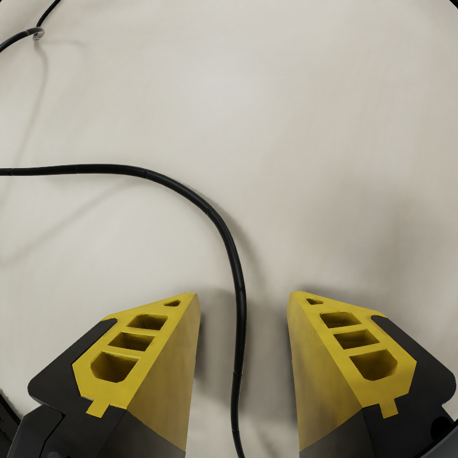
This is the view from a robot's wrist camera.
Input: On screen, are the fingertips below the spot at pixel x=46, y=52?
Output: Yes.
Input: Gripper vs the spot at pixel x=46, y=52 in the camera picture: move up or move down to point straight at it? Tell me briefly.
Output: It's up.
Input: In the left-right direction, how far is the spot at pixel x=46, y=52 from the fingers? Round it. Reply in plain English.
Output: 0.16 meters left to line up with the spot at pixel x=46, y=52.
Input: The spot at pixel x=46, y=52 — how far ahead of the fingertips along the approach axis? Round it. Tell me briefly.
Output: It's 0.10 meters.
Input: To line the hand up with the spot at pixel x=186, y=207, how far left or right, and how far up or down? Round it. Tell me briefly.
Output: 0.03 meters left and 0.03 meters up in the gripper's frame.
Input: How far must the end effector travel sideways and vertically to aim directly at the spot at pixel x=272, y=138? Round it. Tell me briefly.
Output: Roughly 0.01 meters right and 0.06 meters up.
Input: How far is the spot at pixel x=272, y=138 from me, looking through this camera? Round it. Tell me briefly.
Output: Somewhere near 0.10 meters.
